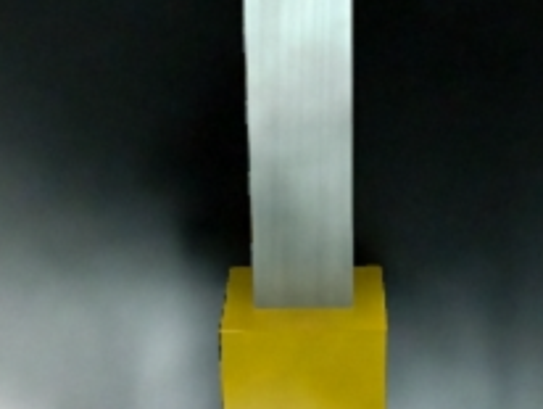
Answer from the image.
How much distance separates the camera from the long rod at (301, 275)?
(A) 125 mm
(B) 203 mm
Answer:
A
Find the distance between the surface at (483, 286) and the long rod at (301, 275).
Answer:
26 mm
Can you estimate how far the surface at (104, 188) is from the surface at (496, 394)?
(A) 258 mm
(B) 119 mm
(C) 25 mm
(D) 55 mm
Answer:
D
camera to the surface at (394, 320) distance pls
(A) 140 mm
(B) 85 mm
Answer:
A
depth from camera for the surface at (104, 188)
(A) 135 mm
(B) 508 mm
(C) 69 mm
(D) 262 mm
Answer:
A
